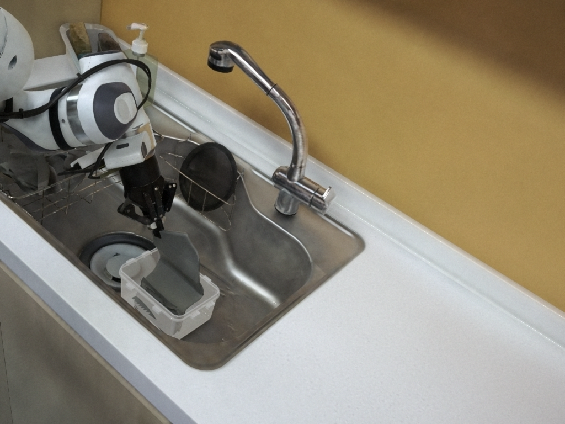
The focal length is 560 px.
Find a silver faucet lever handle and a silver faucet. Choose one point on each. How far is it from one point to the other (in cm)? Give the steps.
Silver faucet lever handle: pixel (319, 199), depth ~ 111.4 cm
Silver faucet: pixel (290, 185), depth ~ 113.8 cm
Offset across the image ~ 6.4 cm
Depth offset = 113.8 - 111.4 = 2.4 cm
Total distance = sqrt(offset across the image**2 + depth offset**2) = sqrt(6.4**2 + 2.4**2) = 6.8 cm
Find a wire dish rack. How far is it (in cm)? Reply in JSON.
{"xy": [42, 190], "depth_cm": 106.7}
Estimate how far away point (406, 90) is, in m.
1.067
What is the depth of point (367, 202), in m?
1.196
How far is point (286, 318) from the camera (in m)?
0.937
